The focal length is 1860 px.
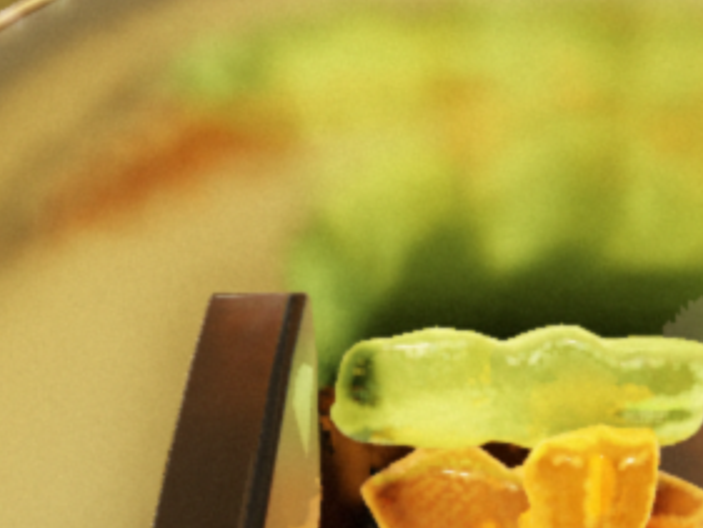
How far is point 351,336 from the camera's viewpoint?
0.161 m

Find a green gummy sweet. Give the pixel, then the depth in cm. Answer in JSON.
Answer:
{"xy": [381, 379], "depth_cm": 15.2}

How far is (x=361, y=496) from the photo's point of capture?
16.8 cm

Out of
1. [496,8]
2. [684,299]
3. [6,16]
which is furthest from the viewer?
[684,299]

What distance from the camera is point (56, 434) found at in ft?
0.502

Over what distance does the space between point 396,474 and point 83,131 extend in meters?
0.045

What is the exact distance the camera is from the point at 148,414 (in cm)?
15.7

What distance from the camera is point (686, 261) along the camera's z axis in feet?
0.509

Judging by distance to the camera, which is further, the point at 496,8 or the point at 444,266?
the point at 444,266

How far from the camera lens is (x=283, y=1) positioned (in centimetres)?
12.6

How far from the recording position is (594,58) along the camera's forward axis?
13.9 cm

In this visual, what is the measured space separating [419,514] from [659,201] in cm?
3.3

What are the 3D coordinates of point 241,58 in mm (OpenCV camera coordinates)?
(-8, -15, 133)

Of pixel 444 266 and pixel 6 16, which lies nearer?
pixel 6 16

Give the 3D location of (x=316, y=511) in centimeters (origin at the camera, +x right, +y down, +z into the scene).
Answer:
(-0.3, 1.9, 14.1)

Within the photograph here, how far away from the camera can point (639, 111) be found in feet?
0.471

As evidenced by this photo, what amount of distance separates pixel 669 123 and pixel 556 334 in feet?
0.065

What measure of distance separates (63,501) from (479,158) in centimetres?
4.4
